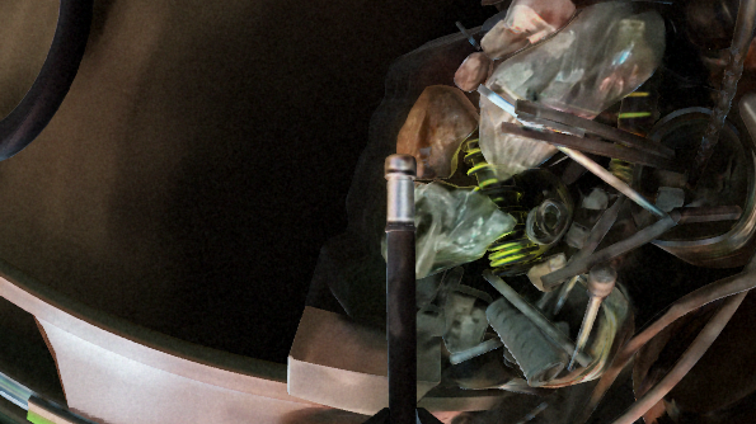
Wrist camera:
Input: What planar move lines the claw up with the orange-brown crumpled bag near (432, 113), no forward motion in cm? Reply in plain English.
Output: Adjust 3.3 cm right and 20.4 cm up.
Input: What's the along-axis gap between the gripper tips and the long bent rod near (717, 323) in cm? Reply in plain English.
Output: 8.8 cm along the approach axis.
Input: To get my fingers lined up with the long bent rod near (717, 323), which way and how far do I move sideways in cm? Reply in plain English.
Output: 27.1 cm right, more or less.
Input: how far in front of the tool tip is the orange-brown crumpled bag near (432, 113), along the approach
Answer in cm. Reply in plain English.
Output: About 29.2 cm, forward only.
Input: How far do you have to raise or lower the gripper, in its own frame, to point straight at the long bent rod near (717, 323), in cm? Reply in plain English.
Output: It's 2.1 cm down.
